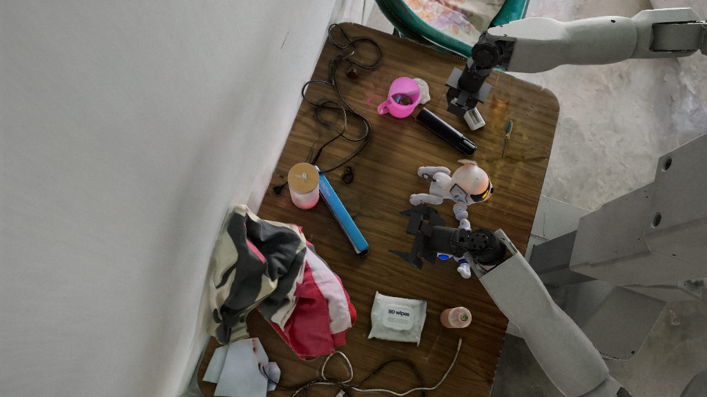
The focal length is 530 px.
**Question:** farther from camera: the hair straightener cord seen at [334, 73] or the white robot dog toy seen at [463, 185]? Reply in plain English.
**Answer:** The farther one is the hair straightener cord.

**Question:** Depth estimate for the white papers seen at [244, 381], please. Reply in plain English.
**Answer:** I'd say 1.26 metres.

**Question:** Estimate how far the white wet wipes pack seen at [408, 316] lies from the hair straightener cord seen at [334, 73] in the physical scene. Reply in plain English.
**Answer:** About 0.69 metres apart.

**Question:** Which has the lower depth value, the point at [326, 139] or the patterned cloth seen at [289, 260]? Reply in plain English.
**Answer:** The nearer one is the patterned cloth seen at [289, 260].

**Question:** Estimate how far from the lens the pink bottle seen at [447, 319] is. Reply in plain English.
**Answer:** I'd say 1.28 metres.

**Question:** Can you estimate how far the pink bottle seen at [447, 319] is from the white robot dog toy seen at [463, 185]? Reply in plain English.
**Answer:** My estimate is 0.33 metres.

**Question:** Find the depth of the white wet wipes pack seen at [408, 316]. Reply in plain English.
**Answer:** About 1.32 metres from the camera.

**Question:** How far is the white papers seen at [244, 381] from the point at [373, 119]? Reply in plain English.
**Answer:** roughly 0.76 metres

